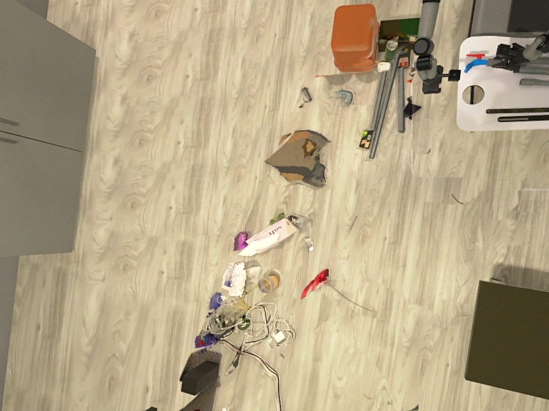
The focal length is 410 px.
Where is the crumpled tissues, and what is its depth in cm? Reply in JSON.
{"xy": [234, 286], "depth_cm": 246.0}
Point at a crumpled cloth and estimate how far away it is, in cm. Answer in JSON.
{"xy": [301, 159], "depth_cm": 230.1}
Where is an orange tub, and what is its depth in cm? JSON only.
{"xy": [354, 41], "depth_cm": 197.9}
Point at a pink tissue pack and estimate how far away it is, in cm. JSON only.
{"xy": [266, 240], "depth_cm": 235.3}
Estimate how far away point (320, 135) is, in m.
2.33
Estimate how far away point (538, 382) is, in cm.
171.6
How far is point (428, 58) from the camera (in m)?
1.59
